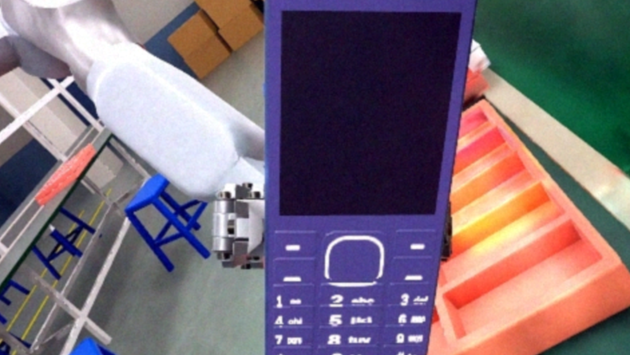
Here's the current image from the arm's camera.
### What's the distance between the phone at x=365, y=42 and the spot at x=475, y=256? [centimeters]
52.2

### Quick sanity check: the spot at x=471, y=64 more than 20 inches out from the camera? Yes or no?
Yes.

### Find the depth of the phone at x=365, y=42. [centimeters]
15.4

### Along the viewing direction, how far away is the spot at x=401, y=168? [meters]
0.170

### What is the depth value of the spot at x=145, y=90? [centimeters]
49.3

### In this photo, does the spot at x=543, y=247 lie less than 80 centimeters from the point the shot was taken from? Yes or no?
Yes.

